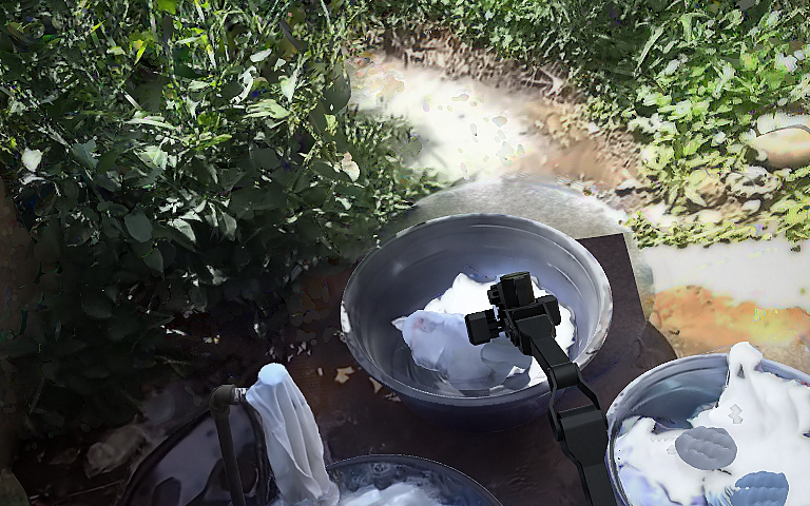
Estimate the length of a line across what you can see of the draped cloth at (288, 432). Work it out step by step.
True size ≈ 9.0 cm
Edges: (264, 441), (316, 423)
Size in pixels = √((316 - 264)² + (441 - 423)²) = 55 px
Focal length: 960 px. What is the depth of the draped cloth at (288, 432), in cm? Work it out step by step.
Distance from the camera = focal length × true size / size in pixels = 960 × 9.0 / 55 = 157.1 cm
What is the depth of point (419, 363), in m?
2.042
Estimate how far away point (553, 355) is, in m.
1.608
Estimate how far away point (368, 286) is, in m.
2.127
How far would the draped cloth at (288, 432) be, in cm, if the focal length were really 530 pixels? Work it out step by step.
Distance from the camera = focal length × true size / size in pixels = 530 × 9.0 / 55 = 86.7 cm
